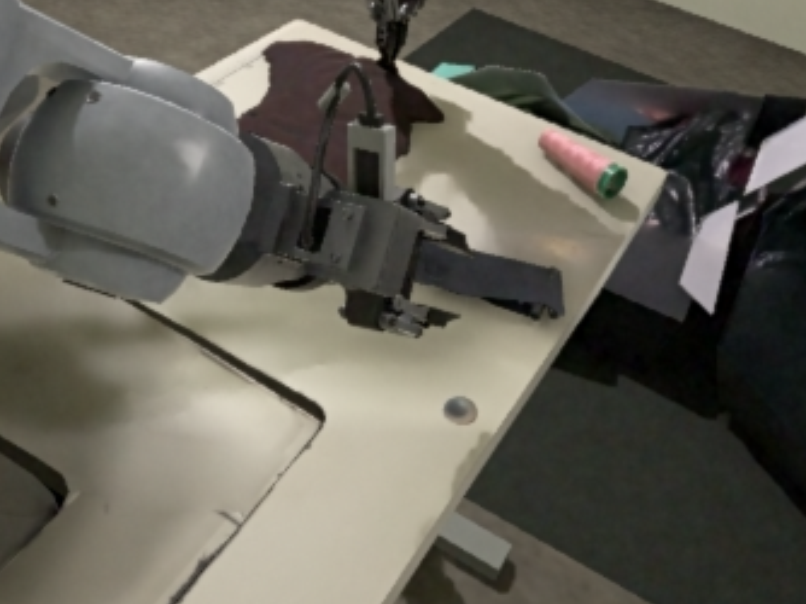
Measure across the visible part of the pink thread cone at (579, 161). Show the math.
Real size ≈ 10.7 cm
Endpoints: (539, 137), (622, 187)
Size in pixels = sqrt((622 - 539)^2 + (187 - 137)^2) = 97 px
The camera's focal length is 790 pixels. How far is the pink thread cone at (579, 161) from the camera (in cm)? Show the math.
Distance = focal length * real size / size in pixels = 790 * 10.7 / 97 = 87.1 cm
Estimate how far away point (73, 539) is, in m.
0.51
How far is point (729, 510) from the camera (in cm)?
146.3
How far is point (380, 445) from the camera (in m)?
0.58
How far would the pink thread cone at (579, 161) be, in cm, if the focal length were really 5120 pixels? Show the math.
Distance = focal length * real size / size in pixels = 5120 * 10.7 / 97 = 564.8 cm
